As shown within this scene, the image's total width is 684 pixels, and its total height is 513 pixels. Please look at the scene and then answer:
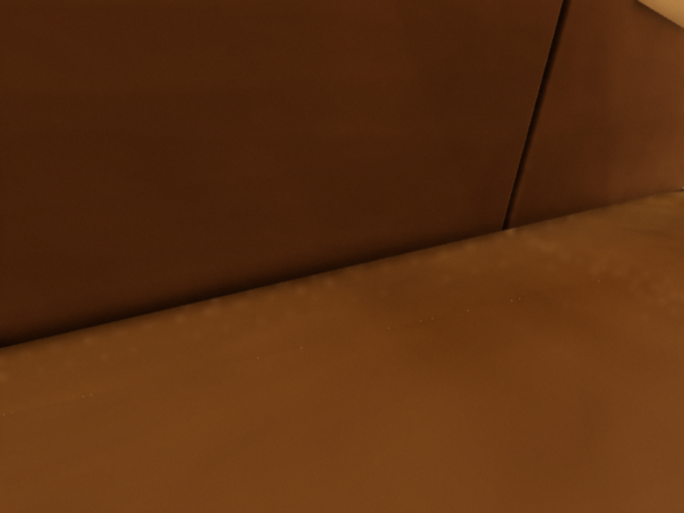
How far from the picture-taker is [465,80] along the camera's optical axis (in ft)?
0.281

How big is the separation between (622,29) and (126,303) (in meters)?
0.225

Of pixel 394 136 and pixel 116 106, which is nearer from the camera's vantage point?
pixel 116 106

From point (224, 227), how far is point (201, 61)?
3.7cm

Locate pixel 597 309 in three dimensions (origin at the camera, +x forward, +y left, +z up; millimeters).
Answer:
(66, -68, -14)

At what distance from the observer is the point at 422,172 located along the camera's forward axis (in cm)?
9.1

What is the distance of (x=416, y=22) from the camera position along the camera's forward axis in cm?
7.1

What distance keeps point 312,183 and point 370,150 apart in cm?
2.2

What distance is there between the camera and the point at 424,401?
0.042 meters

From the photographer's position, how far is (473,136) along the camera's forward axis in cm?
9.7

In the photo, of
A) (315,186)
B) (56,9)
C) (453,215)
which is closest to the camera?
(56,9)

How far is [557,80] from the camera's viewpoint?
107mm

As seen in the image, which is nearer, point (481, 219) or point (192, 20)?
point (192, 20)

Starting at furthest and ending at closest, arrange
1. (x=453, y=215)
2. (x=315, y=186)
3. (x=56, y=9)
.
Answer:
(x=453, y=215)
(x=315, y=186)
(x=56, y=9)

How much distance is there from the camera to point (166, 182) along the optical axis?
0.190 feet

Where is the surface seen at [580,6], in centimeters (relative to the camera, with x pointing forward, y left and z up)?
(9.7, -9.4, 9.9)

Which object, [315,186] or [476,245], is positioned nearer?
[315,186]

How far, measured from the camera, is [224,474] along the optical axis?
0.109 ft

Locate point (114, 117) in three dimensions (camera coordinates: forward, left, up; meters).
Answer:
(0.050, 0.046, 0.028)

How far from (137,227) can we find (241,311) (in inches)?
1.24

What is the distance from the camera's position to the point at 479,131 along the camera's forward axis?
0.097 metres

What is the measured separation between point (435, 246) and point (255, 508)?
10.2 cm
